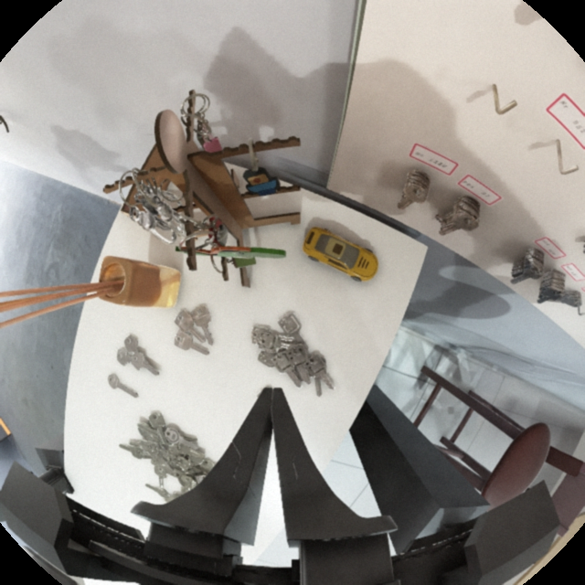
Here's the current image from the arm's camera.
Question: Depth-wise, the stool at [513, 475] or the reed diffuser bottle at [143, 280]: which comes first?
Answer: the reed diffuser bottle

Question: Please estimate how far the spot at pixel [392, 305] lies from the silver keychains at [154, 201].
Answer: 255 mm

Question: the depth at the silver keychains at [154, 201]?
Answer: 147 mm

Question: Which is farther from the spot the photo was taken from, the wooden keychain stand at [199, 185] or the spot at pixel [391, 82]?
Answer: the wooden keychain stand at [199, 185]

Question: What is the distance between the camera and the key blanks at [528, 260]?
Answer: 162 mm

